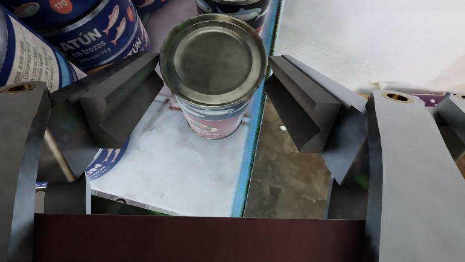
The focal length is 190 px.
[request] Width across the metal can at column 206, row 73, please. Reply in plain English.
[reply] Close to 5.3 cm.
